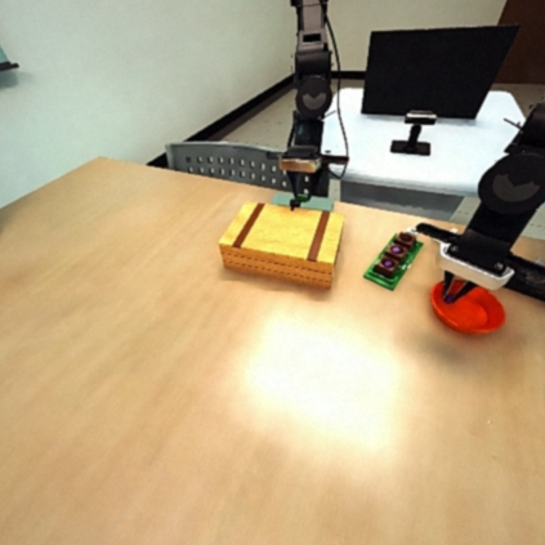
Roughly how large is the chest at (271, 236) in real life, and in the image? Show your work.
True size ≈ 20.2 cm
Endpoints: (229, 227), (338, 250)
Apparent size = √((338 − 229)² + (250 − 227)²) = 111 px
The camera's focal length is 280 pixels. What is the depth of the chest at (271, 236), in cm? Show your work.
Depth = focal length × true size / apparent size = 280 × 20.2 / 111 = 51.0 cm
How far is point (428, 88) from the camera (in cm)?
92.8
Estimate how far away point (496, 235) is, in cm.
35.6
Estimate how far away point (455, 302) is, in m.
0.441
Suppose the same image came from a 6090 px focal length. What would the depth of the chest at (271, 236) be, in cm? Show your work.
Depth = focal length × true size / apparent size = 6090 × 20.2 / 111 = 1108.3 cm
